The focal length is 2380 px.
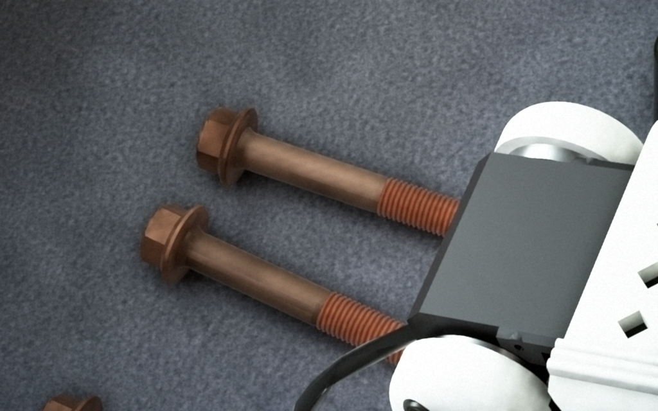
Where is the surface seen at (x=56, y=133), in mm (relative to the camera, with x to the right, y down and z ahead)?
(-67, -18, 590)

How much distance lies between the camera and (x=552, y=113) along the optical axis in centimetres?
34.9

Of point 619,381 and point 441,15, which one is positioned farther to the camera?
point 441,15

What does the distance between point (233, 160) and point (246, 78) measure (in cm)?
3.6

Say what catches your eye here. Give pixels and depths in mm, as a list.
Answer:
- copper bolt (186, 237): 550 mm

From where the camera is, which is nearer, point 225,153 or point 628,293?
point 628,293

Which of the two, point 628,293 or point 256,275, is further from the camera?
point 256,275

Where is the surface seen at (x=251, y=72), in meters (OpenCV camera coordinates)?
(-0.019, -0.033, 0.594)

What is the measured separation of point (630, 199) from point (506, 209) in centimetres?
1.9

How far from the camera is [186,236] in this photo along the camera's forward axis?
0.550 m

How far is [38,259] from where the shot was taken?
57.0 cm

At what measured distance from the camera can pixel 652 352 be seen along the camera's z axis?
1.032 feet

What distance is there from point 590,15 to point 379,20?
0.053 metres

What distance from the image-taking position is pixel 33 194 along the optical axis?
0.580 m

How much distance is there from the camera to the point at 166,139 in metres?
0.585

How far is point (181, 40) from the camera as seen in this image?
0.602 m

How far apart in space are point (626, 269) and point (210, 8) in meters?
0.297

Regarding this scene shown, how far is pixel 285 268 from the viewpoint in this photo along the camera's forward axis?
1.841 ft
